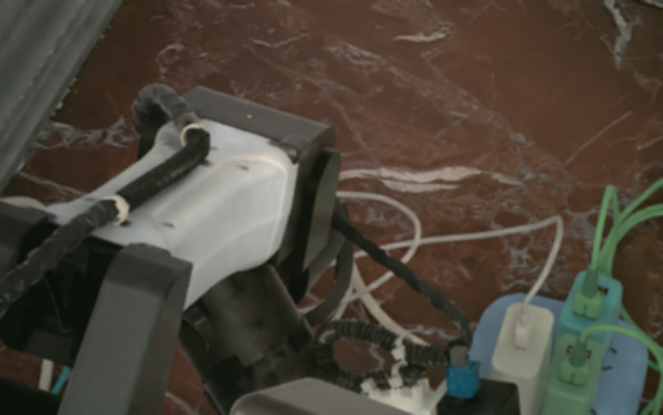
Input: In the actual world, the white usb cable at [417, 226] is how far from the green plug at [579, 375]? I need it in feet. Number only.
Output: 0.5
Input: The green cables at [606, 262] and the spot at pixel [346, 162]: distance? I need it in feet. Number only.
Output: 0.6
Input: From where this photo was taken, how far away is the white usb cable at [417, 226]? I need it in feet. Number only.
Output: 4.8
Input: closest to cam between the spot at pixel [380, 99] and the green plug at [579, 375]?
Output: green plug at [579, 375]
